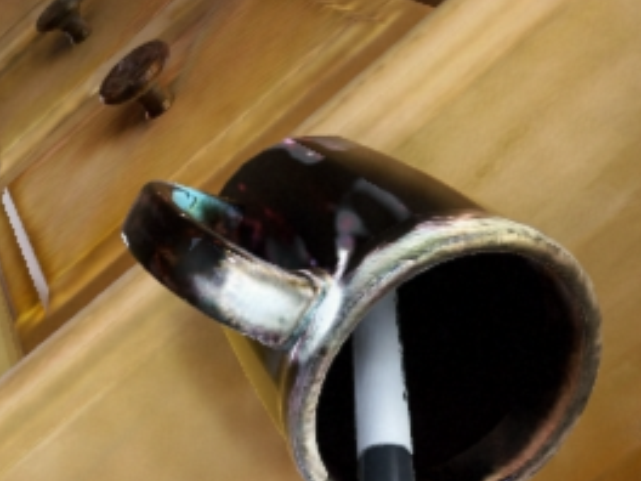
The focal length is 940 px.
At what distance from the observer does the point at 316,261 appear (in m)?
0.198

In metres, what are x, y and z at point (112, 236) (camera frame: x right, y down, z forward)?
(-0.069, -0.001, 0.310)

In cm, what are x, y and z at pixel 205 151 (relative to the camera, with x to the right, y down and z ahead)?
(-3.8, -2.9, 31.3)

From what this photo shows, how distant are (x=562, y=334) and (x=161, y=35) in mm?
282

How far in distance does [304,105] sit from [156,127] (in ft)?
0.221

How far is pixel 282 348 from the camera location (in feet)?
0.616

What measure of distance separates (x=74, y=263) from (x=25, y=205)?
0.070 m

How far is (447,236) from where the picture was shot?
0.184 metres

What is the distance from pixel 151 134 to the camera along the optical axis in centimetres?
34.6

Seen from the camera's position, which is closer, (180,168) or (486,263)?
(486,263)

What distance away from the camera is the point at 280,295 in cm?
17.8

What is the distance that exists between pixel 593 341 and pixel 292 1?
19.6 cm

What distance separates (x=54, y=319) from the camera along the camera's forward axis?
304mm

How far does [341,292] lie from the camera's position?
184mm

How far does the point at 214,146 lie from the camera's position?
12.32 inches
